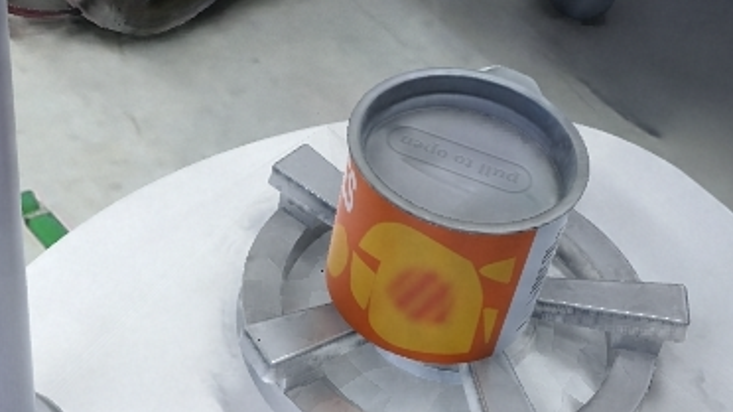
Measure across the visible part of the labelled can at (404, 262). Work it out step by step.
Real size ≈ 6.0 cm
Edges: (331, 244), (537, 297)
Apparent size = √((537 - 331)² + (297 - 244)²) = 213 px
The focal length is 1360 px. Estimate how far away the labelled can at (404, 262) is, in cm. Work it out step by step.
Depth = focal length · real size / apparent size = 1360 · 6.0 / 213 = 38.3 cm
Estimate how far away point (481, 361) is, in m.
0.391
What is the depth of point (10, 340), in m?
0.334
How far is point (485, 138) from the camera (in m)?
0.387
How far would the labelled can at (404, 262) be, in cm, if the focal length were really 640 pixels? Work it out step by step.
Depth = focal length · real size / apparent size = 640 · 6.0 / 213 = 18.0 cm
